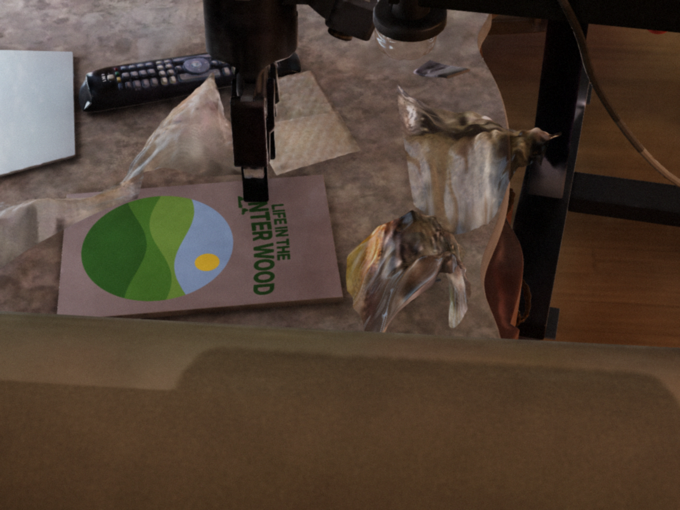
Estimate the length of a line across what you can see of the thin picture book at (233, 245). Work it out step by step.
Actual span ≈ 22.8 cm
Opposite edges: (61, 260), (333, 237)
Span in pixels = √((333 - 61)² + (260 - 237)²) = 273 px
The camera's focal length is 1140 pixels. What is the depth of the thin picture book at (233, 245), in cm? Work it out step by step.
Depth = focal length × actual span / span in pixels = 1140 × 22.8 / 273 = 95.2 cm
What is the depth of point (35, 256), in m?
0.96
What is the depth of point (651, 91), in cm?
201.8
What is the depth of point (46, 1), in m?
1.25
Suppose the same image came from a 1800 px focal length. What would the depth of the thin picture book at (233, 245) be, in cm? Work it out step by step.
Depth = focal length × actual span / span in pixels = 1800 × 22.8 / 273 = 150.3 cm
